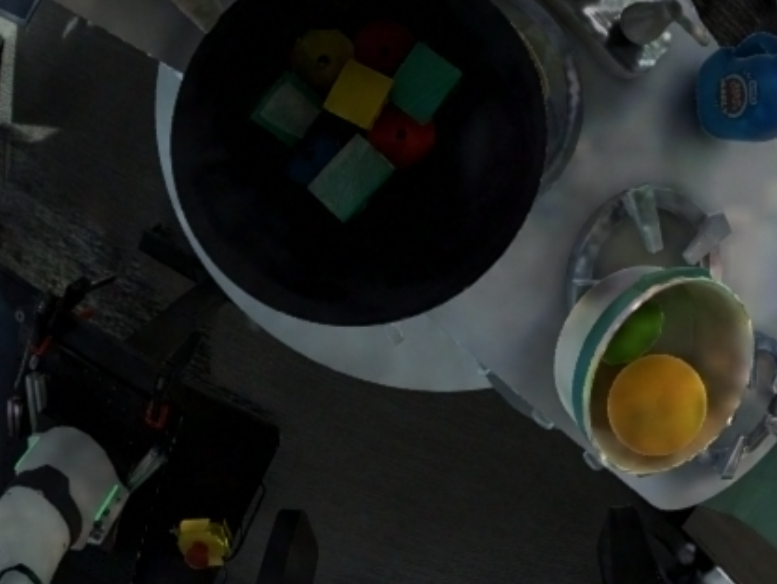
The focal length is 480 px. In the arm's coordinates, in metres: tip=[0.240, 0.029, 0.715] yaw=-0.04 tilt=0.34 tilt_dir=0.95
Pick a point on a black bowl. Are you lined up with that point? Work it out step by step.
Black bowl: at (286, 224)
Spot straight below the gripper: (373, 234)
Gap right in the image ≈ -0.061 m
Gap up in the image ≈ 0.059 m
Image right, in the arm's axes = (cos(yaw), sin(yaw)) = (cos(-0.04), sin(-0.04)) = (0.999, -0.040)
Image up, in the arm's axes = (-sin(yaw), cos(yaw)) = (0.040, 0.999)
Move = gap right × image right + gap up × image up = -0.061 × (0.999, -0.040) + 0.059 × (0.040, 0.999) = (-0.059, 0.061) m
Target = tip + move = (0.240, 0.029) + (-0.059, 0.061) = (0.181, 0.090) m
Distance to move = √((-0.059)² + 0.061²) = 0.085 m
Lined up (within 0.02 m)? 0.085 ≥ 0.02, so no
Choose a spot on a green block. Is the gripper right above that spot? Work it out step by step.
Green block: at (360, 183)
Spot straight below the gripper: (373, 234)
Gap right in the image ≈ -0.020 m
Gap up in the image ≈ 0.079 m
Image right, in the arm's axes = (cos(yaw), sin(yaw)) = (cos(-0.04), sin(-0.04)) = (0.999, -0.040)
Image up, in the arm's axes = (-sin(yaw), cos(yaw)) = (0.040, 0.999)
Move = gap right × image right + gap up × image up = -0.020 × (0.999, -0.040) + 0.079 × (0.040, 0.999) = (-0.017, 0.080) m
Target = tip + move = (0.240, 0.029) + (-0.017, 0.080) = (0.223, 0.109) m
Distance to move = √((-0.017)² + 0.080²) = 0.082 m
Lined up (within 0.02 m)? 0.082 ≥ 0.02, so no
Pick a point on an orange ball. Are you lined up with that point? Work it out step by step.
Orange ball: at (671, 392)
Spot straight below the gripper: (373, 234)
Gap right in the image ≈ 0.147 m
Gap up in the image ≈ -0.034 m
Image right, in the arm's axes = (cos(yaw), sin(yaw)) = (cos(-0.04), sin(-0.04)) = (0.999, -0.040)
Image up, in the arm's axes = (-sin(yaw), cos(yaw)) = (0.040, 0.999)
Move = gap right × image right + gap up × image up = 0.147 × (0.999, -0.040) + (-0.034) × (0.040, 0.999) = (0.145, -0.040) m
Target = tip + move = (0.240, 0.029) + (0.145, -0.040) = (0.385, -0.011) m
Distance to move = √(0.145² + (-0.040)²) = 0.150 m
Lined up (within 0.02 m)? 0.150 ≥ 0.02, so no
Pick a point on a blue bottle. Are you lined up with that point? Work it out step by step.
Blue bottle: at (755, 77)
Spot straight below the gripper: (373, 234)
Gap right in the image ≈ 0.215 m
Gap up in the image ≈ 0.157 m
Image right, in the arm's axes = (cos(yaw), sin(yaw)) = (cos(-0.04), sin(-0.04)) = (0.999, -0.040)
Image up, in the arm's axes = (-sin(yaw), cos(yaw)) = (0.040, 0.999)
Move = gap right × image right + gap up × image up = 0.215 × (0.999, -0.040) + 0.157 × (0.040, 0.999) = (0.221, 0.148) m
Target = tip + move = (0.240, 0.029) + (0.221, 0.148) = (0.461, 0.177) m
Distance to move = √(0.221² + 0.148²) = 0.266 m
Lined up (within 0.02 m)? 0.266 ≥ 0.02, so no
